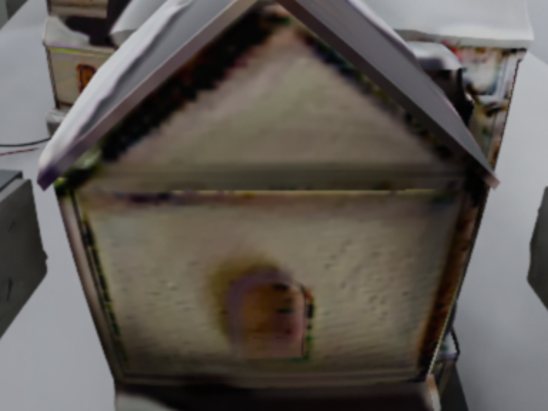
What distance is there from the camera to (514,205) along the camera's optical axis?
0.20 metres

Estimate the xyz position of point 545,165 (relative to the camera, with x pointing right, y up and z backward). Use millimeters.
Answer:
(124, 16, -226)

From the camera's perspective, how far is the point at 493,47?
0.237ft

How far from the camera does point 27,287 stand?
0.07 m

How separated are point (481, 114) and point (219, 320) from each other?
51mm

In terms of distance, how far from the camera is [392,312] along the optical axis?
6.4cm

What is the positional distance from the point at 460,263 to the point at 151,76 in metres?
0.04

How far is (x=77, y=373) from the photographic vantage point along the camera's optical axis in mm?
140

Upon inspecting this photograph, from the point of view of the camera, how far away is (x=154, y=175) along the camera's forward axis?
51 millimetres

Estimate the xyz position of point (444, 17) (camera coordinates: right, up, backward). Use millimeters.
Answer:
(24, 26, -69)

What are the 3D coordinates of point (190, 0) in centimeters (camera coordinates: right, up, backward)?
(-1.0, 2.4, -6.1)

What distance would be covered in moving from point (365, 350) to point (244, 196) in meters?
0.03

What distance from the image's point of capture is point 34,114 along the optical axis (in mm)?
264

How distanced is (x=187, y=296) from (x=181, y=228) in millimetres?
10

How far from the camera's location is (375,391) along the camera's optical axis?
0.07m

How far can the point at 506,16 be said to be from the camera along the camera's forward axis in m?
0.07

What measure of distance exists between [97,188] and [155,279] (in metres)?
0.01
